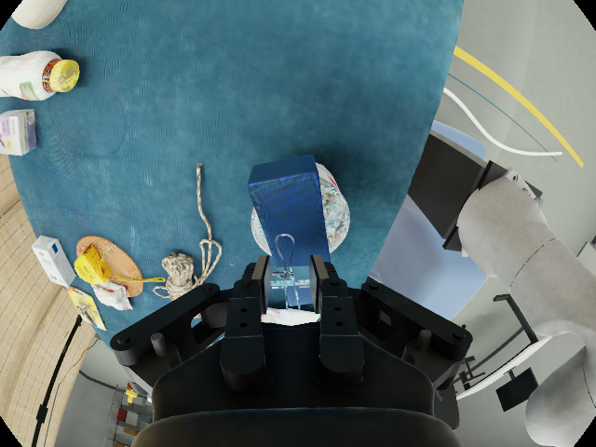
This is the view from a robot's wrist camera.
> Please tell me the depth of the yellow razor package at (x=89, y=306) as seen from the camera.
about 430 mm
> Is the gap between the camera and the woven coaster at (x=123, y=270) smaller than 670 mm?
yes
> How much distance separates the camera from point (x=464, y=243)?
about 350 mm
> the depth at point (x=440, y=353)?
about 69 mm
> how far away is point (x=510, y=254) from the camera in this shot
about 236 mm
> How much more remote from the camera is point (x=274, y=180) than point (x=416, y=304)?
about 81 mm
